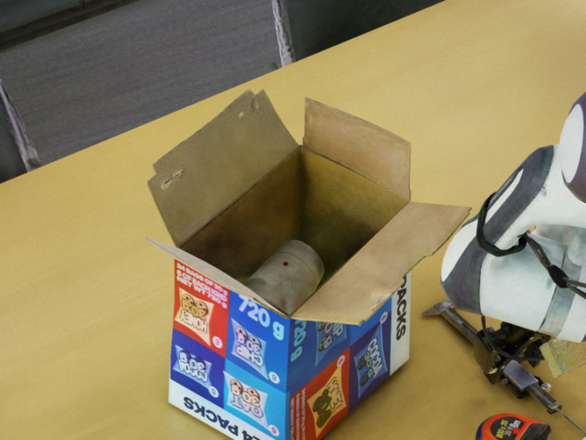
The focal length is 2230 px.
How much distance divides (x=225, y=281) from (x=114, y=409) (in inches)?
12.04

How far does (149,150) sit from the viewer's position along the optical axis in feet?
9.59

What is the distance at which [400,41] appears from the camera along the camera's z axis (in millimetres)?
3143

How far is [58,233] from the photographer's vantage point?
2781 mm

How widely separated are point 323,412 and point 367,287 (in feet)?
0.70

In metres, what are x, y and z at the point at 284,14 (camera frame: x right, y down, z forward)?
(-0.013, -0.290, 3.138)

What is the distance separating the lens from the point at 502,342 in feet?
8.13

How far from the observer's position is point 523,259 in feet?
7.43

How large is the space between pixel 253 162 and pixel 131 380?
0.30m

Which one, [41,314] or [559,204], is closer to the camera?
[559,204]

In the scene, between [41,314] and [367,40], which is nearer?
[41,314]

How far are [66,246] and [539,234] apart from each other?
0.68 meters

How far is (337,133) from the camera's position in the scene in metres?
2.50

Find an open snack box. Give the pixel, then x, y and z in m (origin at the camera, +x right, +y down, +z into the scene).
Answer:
(270, 358), at (-0.024, 0.148, 2.372)

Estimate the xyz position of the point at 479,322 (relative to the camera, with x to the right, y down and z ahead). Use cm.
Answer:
(22.4, 12.3, 266.6)

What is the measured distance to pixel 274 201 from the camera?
8.346 feet

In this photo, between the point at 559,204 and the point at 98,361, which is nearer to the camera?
the point at 559,204

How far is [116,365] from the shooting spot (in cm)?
259.0

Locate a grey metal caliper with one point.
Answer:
(517, 374)
